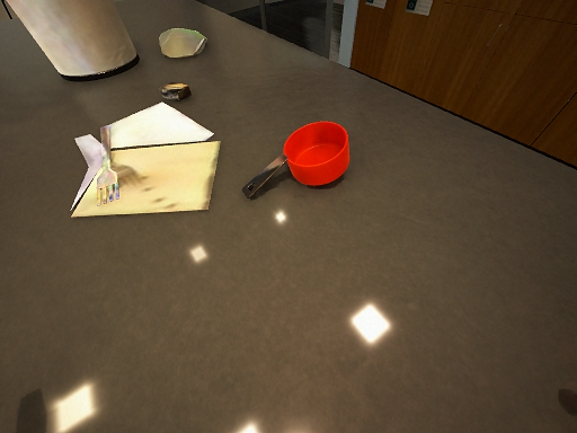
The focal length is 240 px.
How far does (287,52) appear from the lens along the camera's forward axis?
0.559 metres

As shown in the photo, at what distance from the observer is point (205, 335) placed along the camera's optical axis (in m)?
0.184

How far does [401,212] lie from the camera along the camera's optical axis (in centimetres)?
24.9

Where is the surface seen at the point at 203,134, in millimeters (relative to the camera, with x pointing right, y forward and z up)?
(-126, 355, 121)

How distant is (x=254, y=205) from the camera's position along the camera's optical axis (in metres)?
0.265

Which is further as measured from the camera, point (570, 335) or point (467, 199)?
point (467, 199)

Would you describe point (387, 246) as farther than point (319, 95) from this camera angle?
No

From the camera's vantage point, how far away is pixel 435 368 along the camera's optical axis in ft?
0.537

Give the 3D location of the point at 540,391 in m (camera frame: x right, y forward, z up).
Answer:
(0.161, 0.153, -0.112)

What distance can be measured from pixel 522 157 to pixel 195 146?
1.377ft

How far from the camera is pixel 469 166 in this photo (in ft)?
0.941

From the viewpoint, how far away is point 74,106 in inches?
17.29

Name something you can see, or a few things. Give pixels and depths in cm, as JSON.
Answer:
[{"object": "fork", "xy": [112, 180], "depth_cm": 29.4}, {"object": "pale green chunk", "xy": [183, 44], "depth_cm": 55.9}, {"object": "red container", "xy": [322, 155], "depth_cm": 29.4}, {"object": "pale lilac bent sheet", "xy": [92, 160], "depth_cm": 32.8}, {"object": "pale yellow flat sheet", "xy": [135, 170], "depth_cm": 31.0}]

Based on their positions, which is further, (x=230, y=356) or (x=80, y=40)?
(x=80, y=40)

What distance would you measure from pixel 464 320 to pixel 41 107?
705mm

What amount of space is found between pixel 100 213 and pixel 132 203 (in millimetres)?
33

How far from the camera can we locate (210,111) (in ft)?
1.323

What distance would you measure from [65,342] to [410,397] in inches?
10.01
